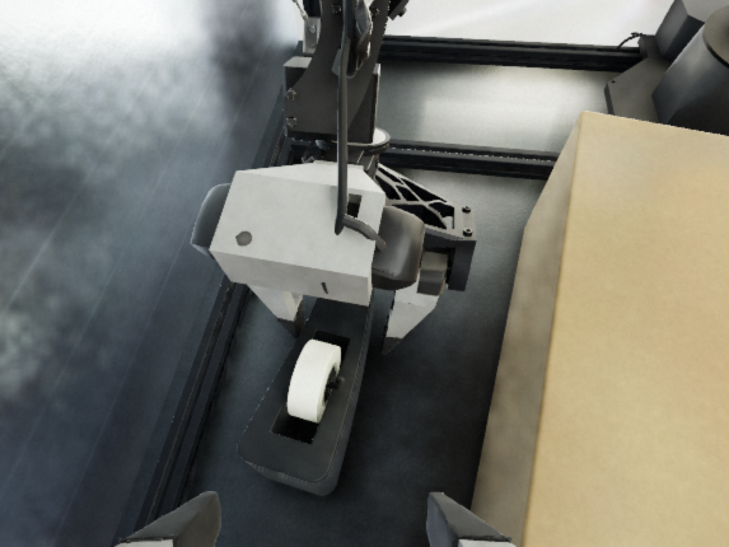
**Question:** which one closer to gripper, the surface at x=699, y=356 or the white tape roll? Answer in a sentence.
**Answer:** Of the surface at x=699, y=356 and the white tape roll, the manipulator's fingertips sit nearer to the white tape roll.

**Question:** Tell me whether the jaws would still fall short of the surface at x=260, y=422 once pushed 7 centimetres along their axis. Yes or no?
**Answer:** yes

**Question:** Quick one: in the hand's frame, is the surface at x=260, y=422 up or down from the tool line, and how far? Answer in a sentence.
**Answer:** The up/down move of the end effector in its own frame that lines it up with the surface at x=260, y=422 is 5.0 centimetres down.

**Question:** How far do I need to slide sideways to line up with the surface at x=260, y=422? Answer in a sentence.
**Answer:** The off-center distance of the surface at x=260, y=422 from the gripper centerline is 4.8 centimetres to the left.

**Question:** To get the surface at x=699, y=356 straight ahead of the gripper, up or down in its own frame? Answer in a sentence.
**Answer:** In the tool frame, pointing straight at the surface at x=699, y=356 requires the gripper to move up.

